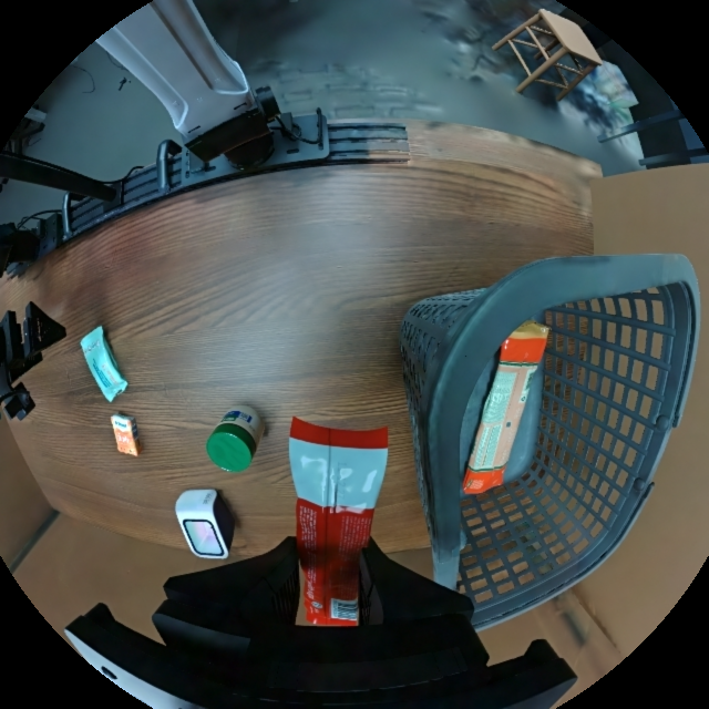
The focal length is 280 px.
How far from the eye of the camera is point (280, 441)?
422 mm

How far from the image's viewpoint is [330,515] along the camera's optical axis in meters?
0.09

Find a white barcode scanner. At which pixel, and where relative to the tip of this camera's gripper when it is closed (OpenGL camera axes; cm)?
[209,531], offset (-27.3, -25.5, -31.4)

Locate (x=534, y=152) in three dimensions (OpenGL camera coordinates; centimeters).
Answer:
(30.2, 33.9, -31.5)

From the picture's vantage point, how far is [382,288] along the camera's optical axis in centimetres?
36.8

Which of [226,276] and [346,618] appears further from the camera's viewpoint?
[226,276]

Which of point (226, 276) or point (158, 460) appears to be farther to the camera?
point (158, 460)

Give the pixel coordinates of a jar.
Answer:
[254, 424]

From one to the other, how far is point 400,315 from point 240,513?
47.8 centimetres

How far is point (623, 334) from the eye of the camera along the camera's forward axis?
0.32 m

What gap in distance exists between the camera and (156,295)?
0.34 meters

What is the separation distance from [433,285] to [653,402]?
1.065 ft

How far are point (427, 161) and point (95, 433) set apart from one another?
0.79 m

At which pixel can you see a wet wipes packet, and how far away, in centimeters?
(96, 360), 34.1 centimeters

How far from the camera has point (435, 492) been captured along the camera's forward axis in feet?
0.40

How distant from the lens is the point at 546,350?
14.09 inches

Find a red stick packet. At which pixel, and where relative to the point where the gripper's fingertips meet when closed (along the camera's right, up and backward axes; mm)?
[326, 550], offset (-1, 12, 15)

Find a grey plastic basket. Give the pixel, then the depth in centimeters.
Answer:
[438, 393], 10.7 centimeters

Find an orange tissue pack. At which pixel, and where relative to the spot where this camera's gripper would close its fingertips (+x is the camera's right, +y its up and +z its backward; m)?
[127,427], offset (-0.397, -0.038, -0.268)

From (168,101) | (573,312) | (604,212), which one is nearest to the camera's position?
(168,101)

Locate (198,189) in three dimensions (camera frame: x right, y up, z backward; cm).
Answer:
(-22.2, 23.4, -30.9)

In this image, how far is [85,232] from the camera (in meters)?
0.29

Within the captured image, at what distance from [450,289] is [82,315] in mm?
632
